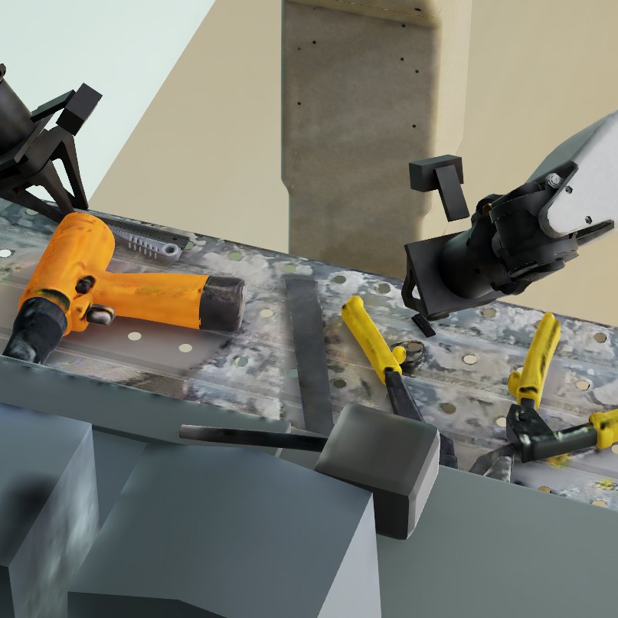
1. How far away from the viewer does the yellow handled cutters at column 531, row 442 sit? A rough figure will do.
About 2.2 m
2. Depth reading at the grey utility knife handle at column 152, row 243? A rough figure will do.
About 2.4 m
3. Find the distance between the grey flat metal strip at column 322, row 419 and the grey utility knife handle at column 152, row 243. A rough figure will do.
About 0.3 m
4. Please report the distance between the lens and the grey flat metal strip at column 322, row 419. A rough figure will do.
About 2.2 m
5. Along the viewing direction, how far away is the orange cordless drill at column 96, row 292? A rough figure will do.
About 2.3 m
